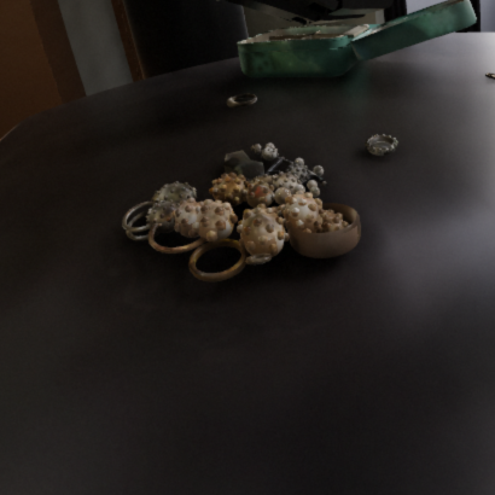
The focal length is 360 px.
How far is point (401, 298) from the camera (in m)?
0.08
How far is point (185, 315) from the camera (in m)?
0.09
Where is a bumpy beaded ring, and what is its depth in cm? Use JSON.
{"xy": [216, 219], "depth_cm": 10.2}
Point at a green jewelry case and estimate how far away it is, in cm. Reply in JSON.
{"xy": [281, 52], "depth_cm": 25.3}
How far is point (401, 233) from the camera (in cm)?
9.9
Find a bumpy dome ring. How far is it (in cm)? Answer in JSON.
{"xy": [161, 211], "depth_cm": 11.6}
